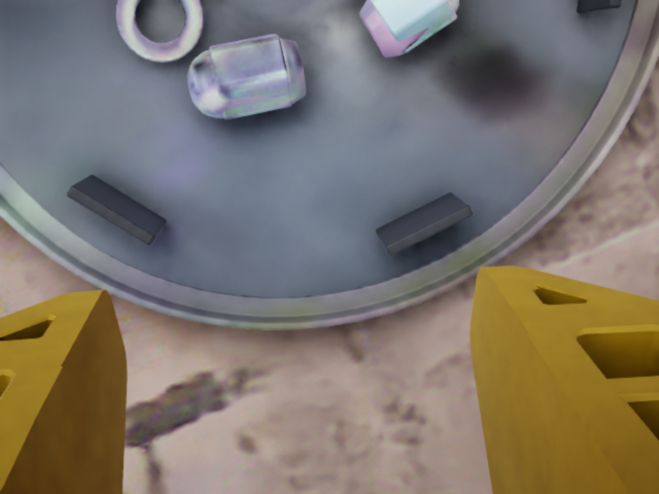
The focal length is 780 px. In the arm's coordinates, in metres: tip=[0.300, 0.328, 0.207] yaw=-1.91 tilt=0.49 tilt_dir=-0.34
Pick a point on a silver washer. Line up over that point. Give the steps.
Silver washer: at (150, 48)
Where the gripper would land: (290, 170)
Gap right in the image: about -0.036 m
Gap up in the image: about 0.035 m
Image right, in the arm's axes = (cos(yaw), sin(yaw)) = (cos(-1.91), sin(-1.91)) = (-0.333, -0.943)
Image up, in the arm's axes = (-sin(yaw), cos(yaw)) = (0.943, -0.333)
Move = gap right * image right + gap up * image up = -0.036 * (-0.333, -0.943) + 0.035 * (0.943, -0.333) = (0.045, 0.022) m
Goal = tip + move = (0.300, 0.328) + (0.045, 0.022) = (0.345, 0.350) m
Length of the move = sqrt(0.045^2 + 0.022^2) = 0.050 m
Lined up before the move (within 0.02 m)? 0.050 >= 0.02, so no
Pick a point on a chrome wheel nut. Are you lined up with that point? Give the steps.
Chrome wheel nut: at (222, 78)
Where the gripper would land: (290, 170)
Gap right in the image: about -0.016 m
Gap up in the image: about 0.027 m
Image right, in the arm's axes = (cos(yaw), sin(yaw)) = (cos(-1.91), sin(-1.91)) = (-0.333, -0.943)
Image up, in the arm's axes = (-sin(yaw), cos(yaw)) = (0.943, -0.333)
Move = gap right * image right + gap up * image up = -0.016 * (-0.333, -0.943) + 0.027 * (0.943, -0.333) = (0.031, 0.006) m
Goal = tip + move = (0.300, 0.328) + (0.031, 0.006) = (0.331, 0.334) m
Length of the move = sqrt(0.031^2 + 0.006^2) = 0.032 m
Lined up (within 0.02 m)? 0.032 >= 0.02, so no
